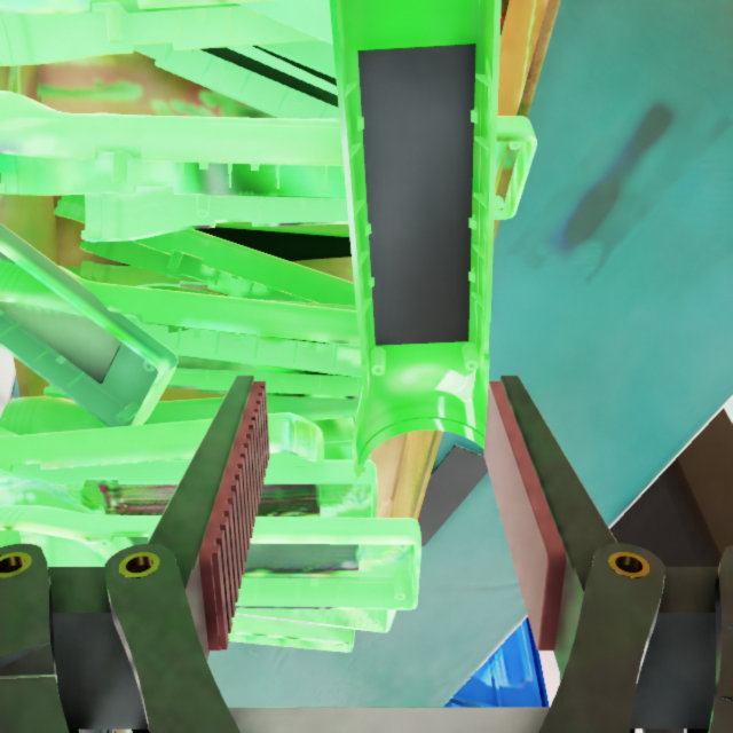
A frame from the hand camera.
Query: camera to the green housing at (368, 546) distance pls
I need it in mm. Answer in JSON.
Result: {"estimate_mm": 316}
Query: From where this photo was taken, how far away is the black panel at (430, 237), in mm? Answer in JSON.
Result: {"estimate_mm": 235}
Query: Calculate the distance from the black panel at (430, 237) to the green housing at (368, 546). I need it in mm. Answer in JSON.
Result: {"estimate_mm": 140}
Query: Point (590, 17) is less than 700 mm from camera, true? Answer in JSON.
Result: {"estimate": true}
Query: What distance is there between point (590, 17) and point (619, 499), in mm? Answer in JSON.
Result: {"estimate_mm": 313}
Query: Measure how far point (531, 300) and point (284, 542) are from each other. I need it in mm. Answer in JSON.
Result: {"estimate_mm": 211}
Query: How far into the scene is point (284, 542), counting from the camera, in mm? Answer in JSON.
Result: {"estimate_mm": 293}
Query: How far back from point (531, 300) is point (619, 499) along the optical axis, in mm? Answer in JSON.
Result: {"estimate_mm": 94}
